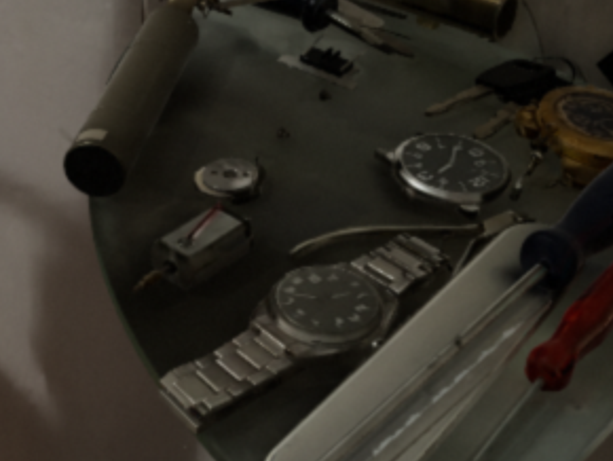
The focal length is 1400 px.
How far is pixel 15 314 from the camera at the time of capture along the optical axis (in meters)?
1.003

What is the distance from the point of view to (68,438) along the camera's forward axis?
103.7 cm

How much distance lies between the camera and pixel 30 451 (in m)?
1.085

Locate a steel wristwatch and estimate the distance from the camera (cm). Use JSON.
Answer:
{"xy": [326, 326], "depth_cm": 43.3}

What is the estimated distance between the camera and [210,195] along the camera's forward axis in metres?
0.504

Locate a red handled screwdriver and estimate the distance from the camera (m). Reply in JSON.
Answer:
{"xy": [569, 347], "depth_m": 0.437}

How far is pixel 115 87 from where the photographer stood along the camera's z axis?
0.519 m

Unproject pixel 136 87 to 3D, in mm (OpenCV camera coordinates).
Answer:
(-63, -53, 520)

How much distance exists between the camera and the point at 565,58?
61.1cm

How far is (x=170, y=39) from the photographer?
0.554 meters

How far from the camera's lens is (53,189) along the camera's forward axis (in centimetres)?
90.0

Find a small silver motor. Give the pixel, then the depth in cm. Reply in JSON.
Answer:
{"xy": [178, 252], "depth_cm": 45.5}
